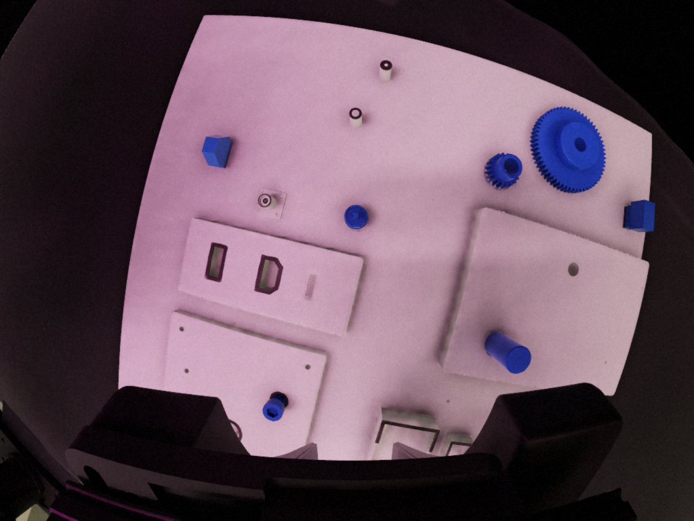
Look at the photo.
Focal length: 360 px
Operator: Determine whether the blue block at [217, 157] is positioned at a distance of less than 0.08m from the camera. True or false?
Robot: False.
Operator: Find the real distance, not the image one, between the blue socket-head screw at [268, 410] and the small blue gear at [514, 167].
Robot: Measured in 3D, the distance from the blue socket-head screw at [268, 410] to the small blue gear at [514, 167] is 0.218m.
Operator: Compute the depth of point [287, 98] in camera coordinates.
Robot: The camera sees point [287, 98] at a depth of 0.223m.
Operator: distance from camera to the large blue gear at [567, 146]?
Robot: Along the camera's viewing axis, the large blue gear at [567, 146] is 0.196m out.
Operator: Find the depth of the blue socket-head screw at [268, 410].
Robot: The blue socket-head screw at [268, 410] has a depth from the camera of 0.206m.
Operator: Depth to the small blue gear at [514, 167], please.
Robot: The camera sees the small blue gear at [514, 167] at a depth of 0.205m.
Operator: Estimate the true distance between the blue block at [217, 157] and the large blue gear at [567, 146].
Robot: Measured point to point, the blue block at [217, 157] and the large blue gear at [567, 146] are 0.227m apart.
